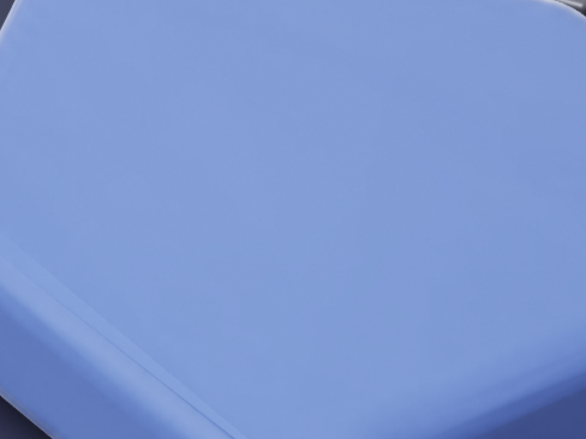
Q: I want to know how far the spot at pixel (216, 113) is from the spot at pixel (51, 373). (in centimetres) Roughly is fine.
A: About 4 centimeters
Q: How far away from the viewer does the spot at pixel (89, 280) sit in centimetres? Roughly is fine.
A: About 35 centimeters
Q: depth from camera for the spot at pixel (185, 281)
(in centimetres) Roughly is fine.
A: About 35 centimeters
